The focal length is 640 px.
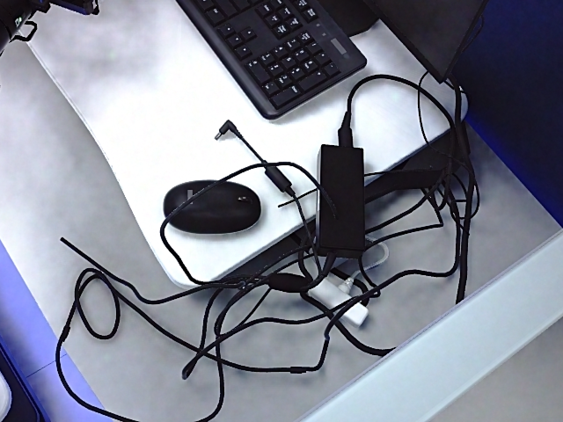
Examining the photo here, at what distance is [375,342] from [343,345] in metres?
0.038

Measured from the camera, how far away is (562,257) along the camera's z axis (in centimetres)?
30.2

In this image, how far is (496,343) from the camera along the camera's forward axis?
0.916ft

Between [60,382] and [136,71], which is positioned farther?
[60,382]

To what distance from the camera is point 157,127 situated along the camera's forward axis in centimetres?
76.7

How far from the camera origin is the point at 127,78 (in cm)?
79.2

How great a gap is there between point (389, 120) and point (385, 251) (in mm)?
166

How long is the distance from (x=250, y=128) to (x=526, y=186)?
38.4 centimetres

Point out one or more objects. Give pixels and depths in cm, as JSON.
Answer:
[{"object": "black power cable", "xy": [277, 178], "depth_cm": 73.8}]

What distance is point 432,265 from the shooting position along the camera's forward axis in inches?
31.22

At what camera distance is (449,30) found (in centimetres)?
62.1

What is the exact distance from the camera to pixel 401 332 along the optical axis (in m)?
0.750

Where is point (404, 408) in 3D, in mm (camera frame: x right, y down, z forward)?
(50, 81, 262)

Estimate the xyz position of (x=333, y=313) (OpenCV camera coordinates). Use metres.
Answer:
(0.061, 0.120, 0.750)

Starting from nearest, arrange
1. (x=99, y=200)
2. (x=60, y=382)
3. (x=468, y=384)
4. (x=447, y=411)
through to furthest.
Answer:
(x=468, y=384), (x=447, y=411), (x=99, y=200), (x=60, y=382)

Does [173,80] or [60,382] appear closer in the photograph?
[173,80]

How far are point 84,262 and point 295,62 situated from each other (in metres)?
0.349

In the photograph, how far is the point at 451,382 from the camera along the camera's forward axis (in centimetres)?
26.9
